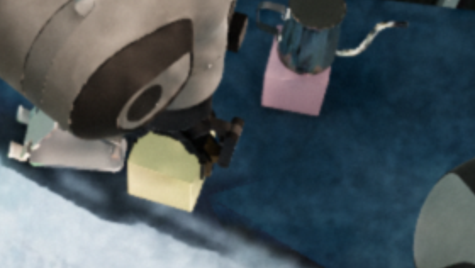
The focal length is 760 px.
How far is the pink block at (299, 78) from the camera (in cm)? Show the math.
Actual span: about 7.2 cm
Edges: (266, 70), (327, 85)
Span in pixels = sqrt((327 - 266)^2 + (85 - 70)^2) = 63 px
Depth = focal length * actual span / span in pixels = 760 * 7.2 / 63 = 86.9 cm
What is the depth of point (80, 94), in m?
0.48
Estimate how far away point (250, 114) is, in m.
0.93
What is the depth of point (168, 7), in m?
0.50
